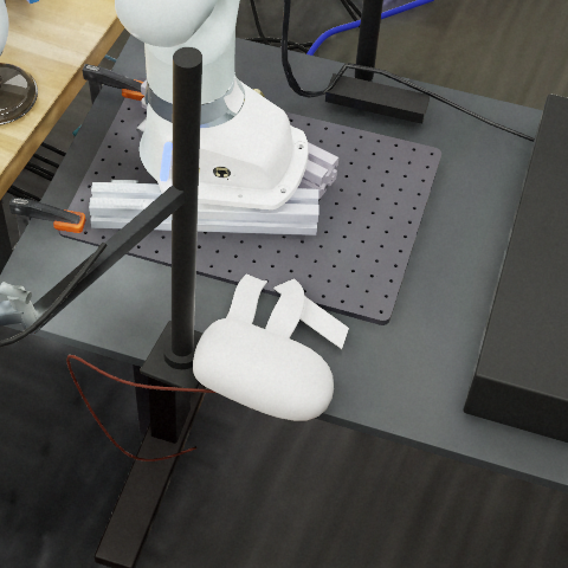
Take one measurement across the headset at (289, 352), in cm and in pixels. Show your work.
True size ≈ 14.8 cm
Edges: (223, 319), (332, 374)
Apparent size = sqrt((332 - 223)^2 + (374 - 319)^2) = 122 px
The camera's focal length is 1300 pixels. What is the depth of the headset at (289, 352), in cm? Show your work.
Depth = focal length * true size / apparent size = 1300 * 14.8 / 122 = 157.7 cm
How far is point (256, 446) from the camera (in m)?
2.418
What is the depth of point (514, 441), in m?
1.555
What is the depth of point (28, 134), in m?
1.864
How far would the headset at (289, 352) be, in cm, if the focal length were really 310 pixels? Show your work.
Depth = focal length * true size / apparent size = 310 * 14.8 / 122 = 37.6 cm
